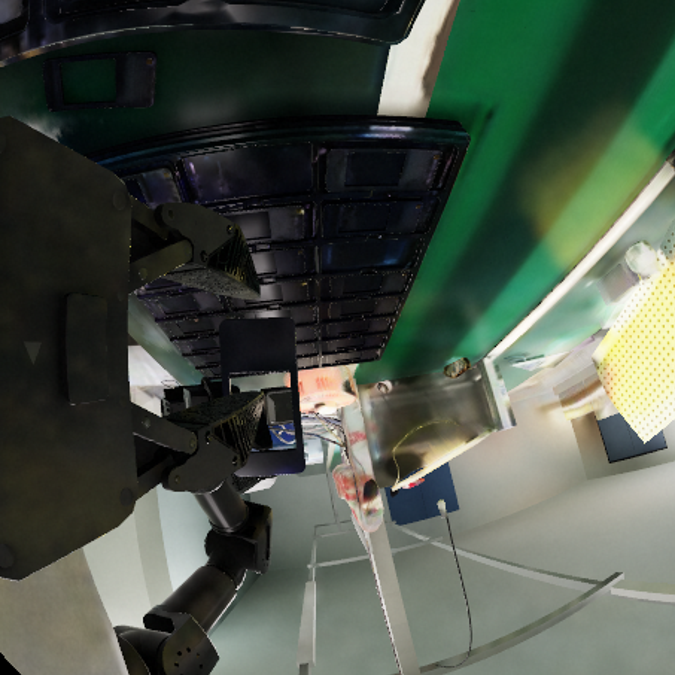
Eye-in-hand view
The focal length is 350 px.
The side of the gripper that the black tray grid at (234,181) is on is the left.
Lining the jaws up with point (599,128) requires a translation of thirty-three centimetres to the right and twenty-six centimetres up.
The gripper's remaining advance to be level with the black tray grid at (234,181) is seven centimetres.
Per the wrist feed, pointing the jaws at the black tray grid at (234,181) needs a move up.
To be level with point (258,224), the gripper must still advance thirteen centimetres.
